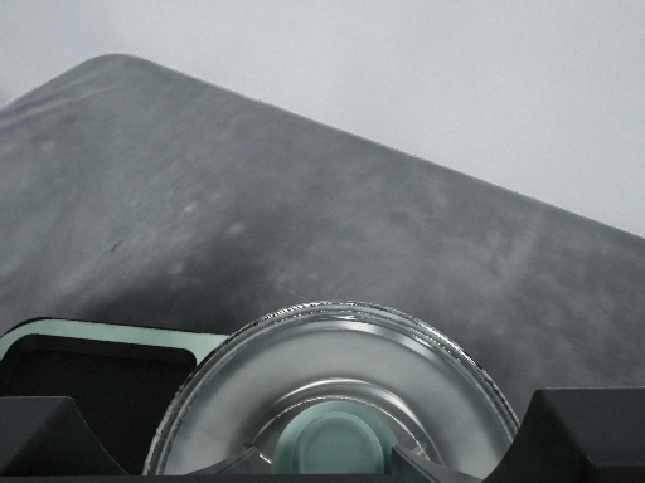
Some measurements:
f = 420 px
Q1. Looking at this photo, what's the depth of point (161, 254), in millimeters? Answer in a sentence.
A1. The distance from the camera to point (161, 254) is 415 mm.

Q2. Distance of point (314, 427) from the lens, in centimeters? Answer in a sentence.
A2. The range from the camera to point (314, 427) is 13.6 cm.

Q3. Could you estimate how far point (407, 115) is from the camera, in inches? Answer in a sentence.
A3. Seen from the camera, point (407, 115) lies at a depth of 18.3 in.

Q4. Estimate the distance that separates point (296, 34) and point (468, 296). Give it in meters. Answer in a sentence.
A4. Measured point to point, point (296, 34) and point (468, 296) are 0.337 m apart.

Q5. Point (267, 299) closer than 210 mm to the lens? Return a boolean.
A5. False

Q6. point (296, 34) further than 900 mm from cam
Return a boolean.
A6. False

